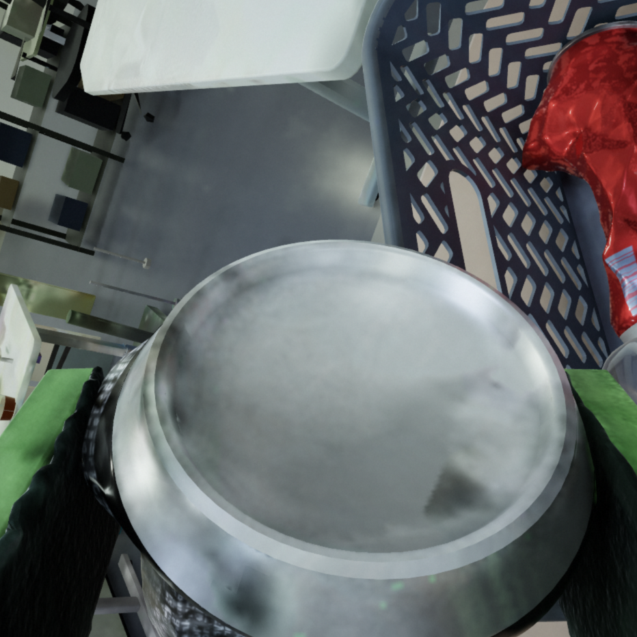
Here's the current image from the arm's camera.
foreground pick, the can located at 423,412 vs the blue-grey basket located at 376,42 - The can
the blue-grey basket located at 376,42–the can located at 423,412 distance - 8.4 inches
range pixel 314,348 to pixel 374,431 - 0.5 inches
